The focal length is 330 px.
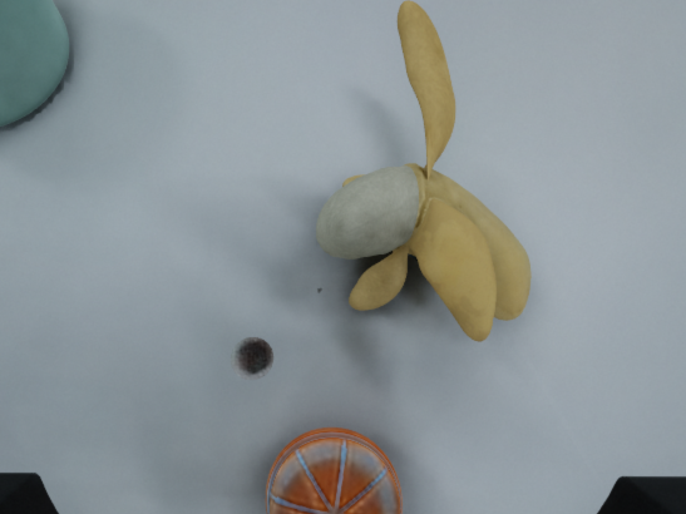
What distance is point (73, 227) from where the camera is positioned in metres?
0.179

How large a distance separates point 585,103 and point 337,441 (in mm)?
246

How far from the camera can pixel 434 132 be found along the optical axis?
146 millimetres

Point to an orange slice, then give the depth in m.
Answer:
(306, 493), 0.115 m

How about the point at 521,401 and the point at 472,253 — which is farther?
the point at 521,401

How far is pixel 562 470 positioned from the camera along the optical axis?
0.163 meters

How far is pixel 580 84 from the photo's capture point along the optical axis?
0.236 meters

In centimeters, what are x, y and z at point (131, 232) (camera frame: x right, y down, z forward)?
(-12.6, -1.3, 18.1)

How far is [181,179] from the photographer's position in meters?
0.194

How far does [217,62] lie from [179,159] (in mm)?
73

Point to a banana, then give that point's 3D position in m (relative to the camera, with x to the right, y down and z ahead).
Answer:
(398,203), at (0.021, -0.020, 0.143)

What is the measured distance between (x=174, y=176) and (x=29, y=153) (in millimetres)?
94

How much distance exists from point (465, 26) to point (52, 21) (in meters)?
0.254

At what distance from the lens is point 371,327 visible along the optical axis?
17.6 centimetres

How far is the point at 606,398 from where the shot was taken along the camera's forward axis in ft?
0.577

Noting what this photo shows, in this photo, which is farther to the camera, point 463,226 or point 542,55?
point 542,55

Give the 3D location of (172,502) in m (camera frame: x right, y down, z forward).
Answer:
(-0.086, 0.123, 0.140)

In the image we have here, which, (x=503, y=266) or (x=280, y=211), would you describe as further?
(x=280, y=211)

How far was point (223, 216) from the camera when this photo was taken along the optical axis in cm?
18.9
